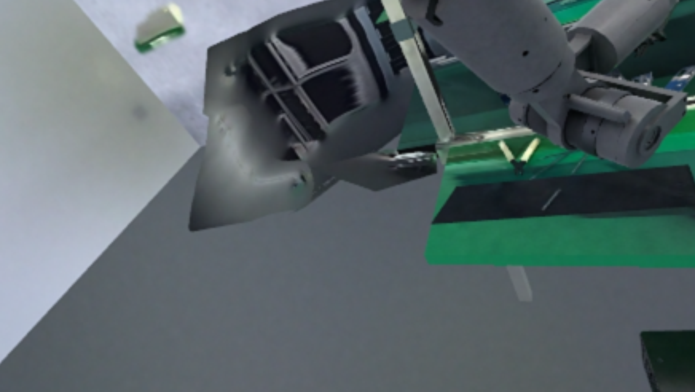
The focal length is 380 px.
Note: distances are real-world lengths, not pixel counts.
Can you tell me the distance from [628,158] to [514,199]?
0.397 metres

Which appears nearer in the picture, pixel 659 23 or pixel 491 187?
pixel 659 23

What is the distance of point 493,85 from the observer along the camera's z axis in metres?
0.316

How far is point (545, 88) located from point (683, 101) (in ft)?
0.486

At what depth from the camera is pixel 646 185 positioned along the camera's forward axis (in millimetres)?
622

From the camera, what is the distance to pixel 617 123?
0.337m

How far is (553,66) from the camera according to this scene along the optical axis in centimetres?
29.0

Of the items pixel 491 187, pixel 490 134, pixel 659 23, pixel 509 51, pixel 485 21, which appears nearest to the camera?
pixel 485 21

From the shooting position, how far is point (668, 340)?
0.757 metres

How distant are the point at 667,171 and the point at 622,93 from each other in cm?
39.4

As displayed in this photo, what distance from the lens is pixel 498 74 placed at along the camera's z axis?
292 mm

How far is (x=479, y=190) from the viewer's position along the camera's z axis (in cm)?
79.3

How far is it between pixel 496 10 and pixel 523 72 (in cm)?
6.7

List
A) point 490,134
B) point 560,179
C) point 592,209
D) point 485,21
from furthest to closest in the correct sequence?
point 490,134 > point 560,179 > point 592,209 > point 485,21

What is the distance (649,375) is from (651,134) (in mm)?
735

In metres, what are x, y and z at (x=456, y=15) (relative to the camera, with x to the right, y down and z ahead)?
(0.074, -0.120, 0.239)

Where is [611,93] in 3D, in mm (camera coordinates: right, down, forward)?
(260, -101, 352)

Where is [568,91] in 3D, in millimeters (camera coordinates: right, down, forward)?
(220, -104, 358)

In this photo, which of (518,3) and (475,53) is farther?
(475,53)

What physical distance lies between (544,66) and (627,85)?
158 millimetres

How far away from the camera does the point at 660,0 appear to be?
1.346 ft

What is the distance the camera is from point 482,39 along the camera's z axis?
0.257 meters
